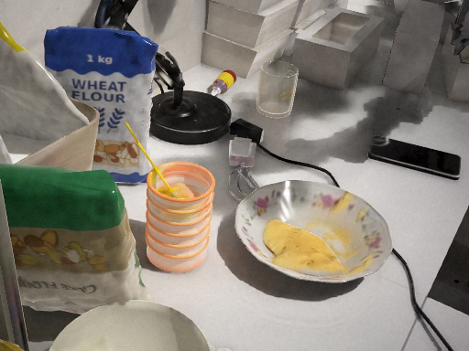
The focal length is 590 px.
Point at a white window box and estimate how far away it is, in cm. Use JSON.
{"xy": [323, 50], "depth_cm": 119.2}
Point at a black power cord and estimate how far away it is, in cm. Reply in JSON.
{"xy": [253, 133], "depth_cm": 99.5}
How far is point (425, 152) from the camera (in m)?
1.021
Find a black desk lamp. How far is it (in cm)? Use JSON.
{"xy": [190, 121], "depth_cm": 99.6}
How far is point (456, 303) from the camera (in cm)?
145.9
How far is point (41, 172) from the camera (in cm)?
50.4
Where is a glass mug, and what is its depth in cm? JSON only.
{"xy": [279, 85], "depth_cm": 105.2}
